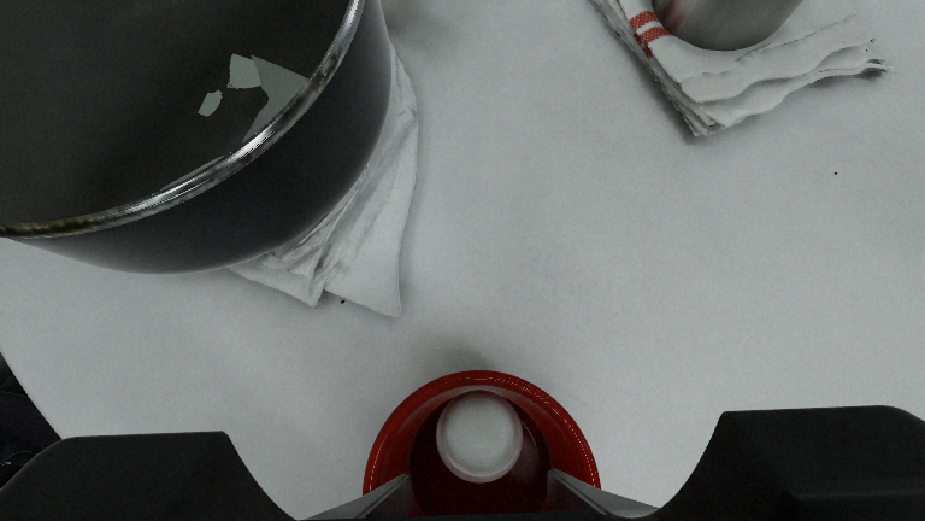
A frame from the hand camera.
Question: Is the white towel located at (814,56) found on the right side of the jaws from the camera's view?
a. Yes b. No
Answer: a

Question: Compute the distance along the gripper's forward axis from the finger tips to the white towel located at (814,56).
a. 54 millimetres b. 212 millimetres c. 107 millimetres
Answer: b

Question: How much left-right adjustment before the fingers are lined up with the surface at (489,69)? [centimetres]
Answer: Right by 1.4 centimetres.

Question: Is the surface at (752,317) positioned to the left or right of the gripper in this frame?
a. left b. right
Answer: b

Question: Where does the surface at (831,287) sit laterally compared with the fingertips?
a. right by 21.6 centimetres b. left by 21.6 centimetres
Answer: a

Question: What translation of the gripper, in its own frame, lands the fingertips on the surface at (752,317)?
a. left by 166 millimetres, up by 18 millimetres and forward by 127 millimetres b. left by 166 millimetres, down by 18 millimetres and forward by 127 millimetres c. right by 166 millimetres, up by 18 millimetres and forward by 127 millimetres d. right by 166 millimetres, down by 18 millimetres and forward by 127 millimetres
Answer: d

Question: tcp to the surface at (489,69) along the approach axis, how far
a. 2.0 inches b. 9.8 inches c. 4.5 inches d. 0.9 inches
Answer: b

